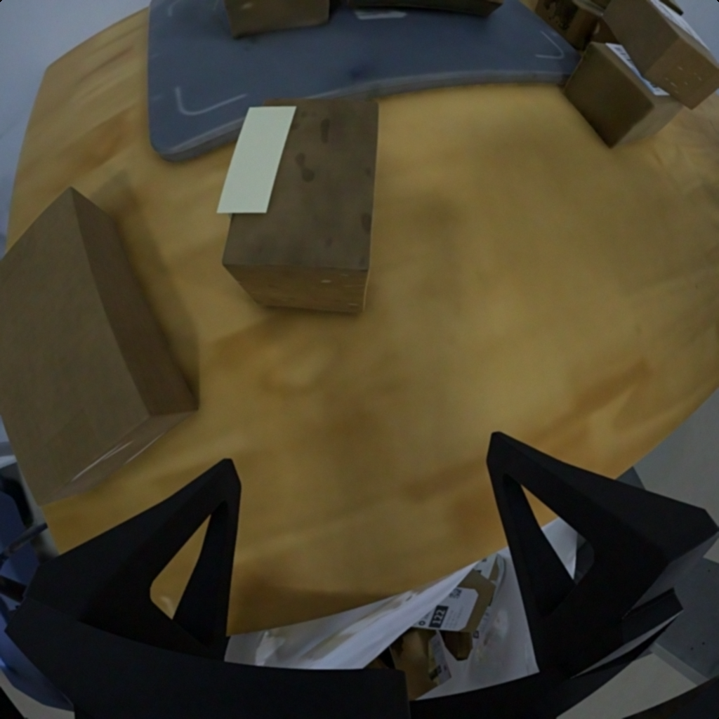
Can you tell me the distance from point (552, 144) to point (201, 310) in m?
0.342

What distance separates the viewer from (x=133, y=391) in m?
0.156

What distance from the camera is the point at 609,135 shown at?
0.245 m

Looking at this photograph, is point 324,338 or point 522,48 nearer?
point 324,338

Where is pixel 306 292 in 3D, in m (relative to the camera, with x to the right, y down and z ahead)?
(-0.029, -0.037, 0.189)

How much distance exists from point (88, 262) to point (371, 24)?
0.353m

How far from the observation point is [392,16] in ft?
0.820

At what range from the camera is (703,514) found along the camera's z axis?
0.038 m

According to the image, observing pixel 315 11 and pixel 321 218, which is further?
pixel 315 11

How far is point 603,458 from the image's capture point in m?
0.221

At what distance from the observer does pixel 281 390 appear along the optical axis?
22.1 cm

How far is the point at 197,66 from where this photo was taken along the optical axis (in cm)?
23.5

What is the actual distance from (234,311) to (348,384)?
0.303 ft

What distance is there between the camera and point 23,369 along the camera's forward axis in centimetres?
15.5

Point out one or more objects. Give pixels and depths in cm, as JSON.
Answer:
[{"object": "brown parcel", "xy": [292, 239], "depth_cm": 15.5}]

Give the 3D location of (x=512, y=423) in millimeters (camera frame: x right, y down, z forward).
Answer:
(106, 44, 223)

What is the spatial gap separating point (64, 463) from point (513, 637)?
1.982 feet
